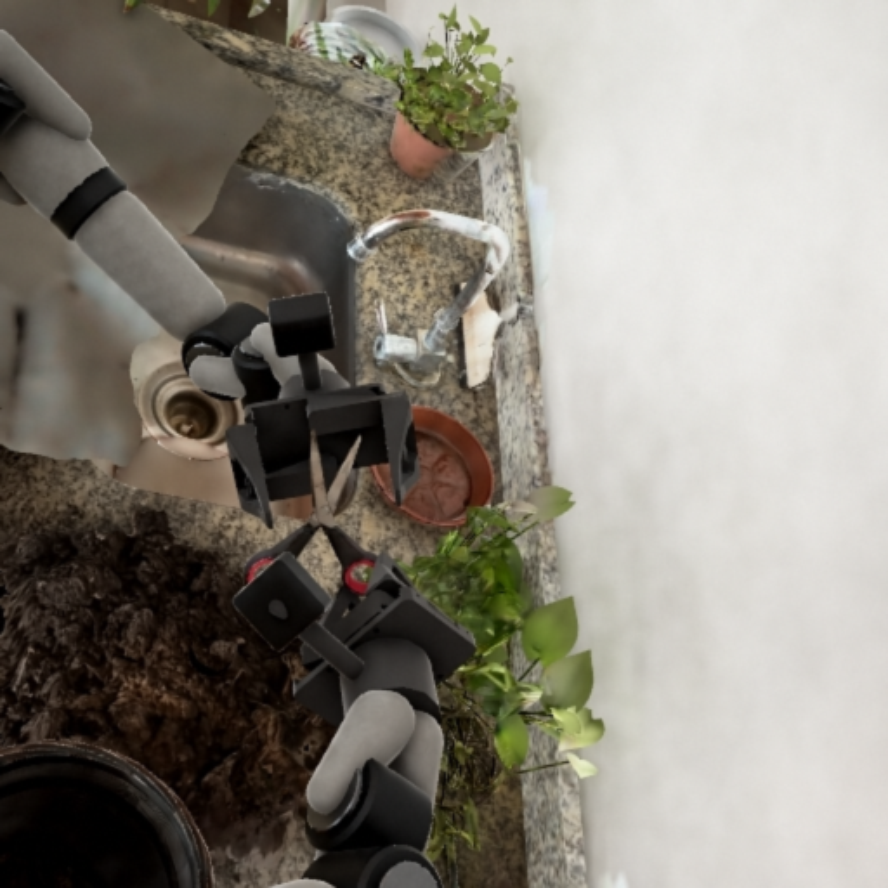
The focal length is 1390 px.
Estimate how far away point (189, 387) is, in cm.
159.9
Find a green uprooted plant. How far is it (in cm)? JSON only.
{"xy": [457, 580], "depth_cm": 117.4}
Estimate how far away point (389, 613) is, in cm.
83.3
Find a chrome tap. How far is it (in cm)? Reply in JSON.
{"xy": [404, 361], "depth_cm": 147.8}
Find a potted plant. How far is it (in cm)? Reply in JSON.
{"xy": [424, 137], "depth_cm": 161.0}
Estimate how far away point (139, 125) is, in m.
1.50
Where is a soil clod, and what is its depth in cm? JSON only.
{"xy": [71, 574], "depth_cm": 117.4}
